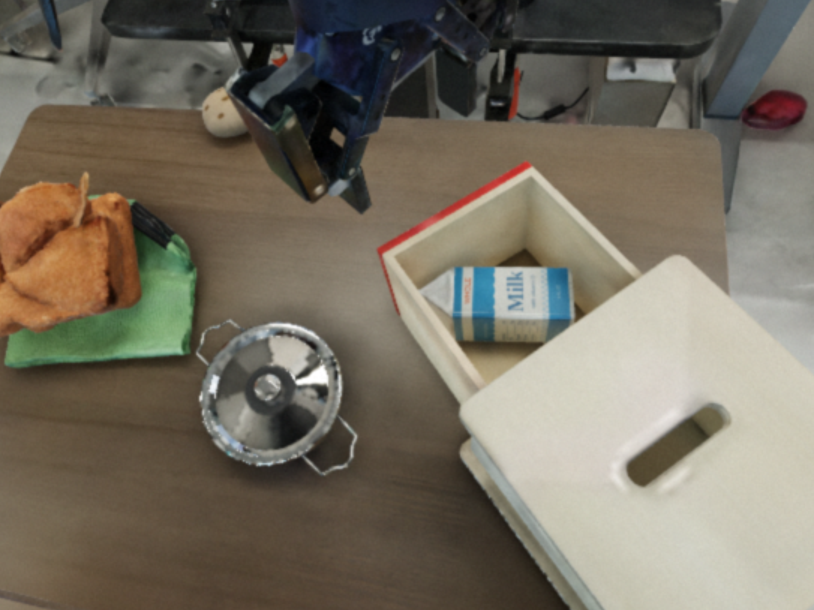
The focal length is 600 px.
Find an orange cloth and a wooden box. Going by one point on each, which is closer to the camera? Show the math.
Orange cloth: at (50, 278), depth ≈ 42.1 cm
Wooden box: at (772, 502), depth ≈ 26.6 cm
Depths: 26.6 < 42.1
Answer: wooden box
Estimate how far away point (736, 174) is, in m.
1.232
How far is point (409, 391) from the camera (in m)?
0.423
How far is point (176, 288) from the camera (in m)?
0.468
